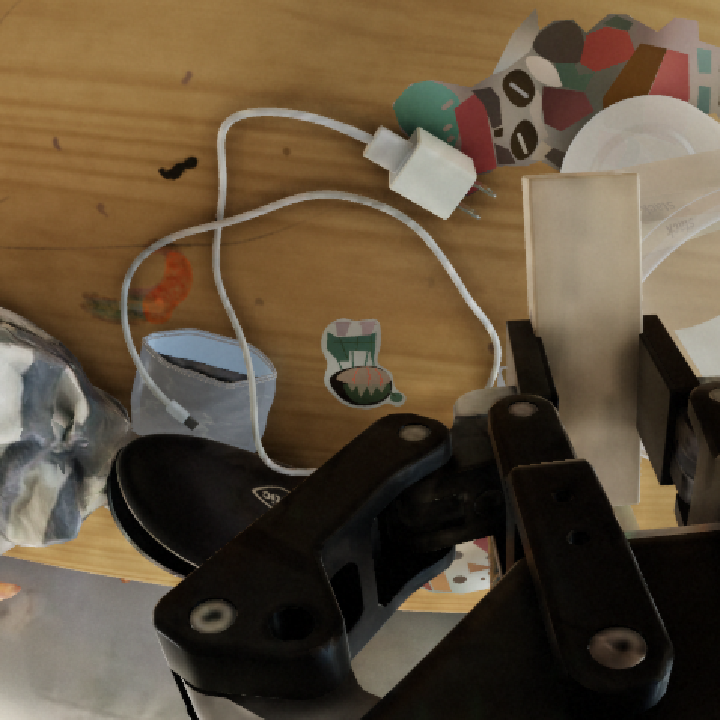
Along the camera's optical axis, how much farther is the spot at pixel (56, 478) than the white charging cable seen at (381, 142)? [millimeters] Answer in JSON.
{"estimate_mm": 71}

At what distance from the camera does the spot at pixel (437, 169) appear? [millimeters] Answer in JSON.
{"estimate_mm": 305}

Compute the depth of the spot at pixel (68, 628) in camera coordinates. [millimeters] Answer in JSON.
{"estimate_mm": 1160}

What's the length of the vector from the spot at pixel (582, 184) to the white charging cable seen at (381, 142)? [millimeters] Answer in JSON.
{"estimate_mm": 176}

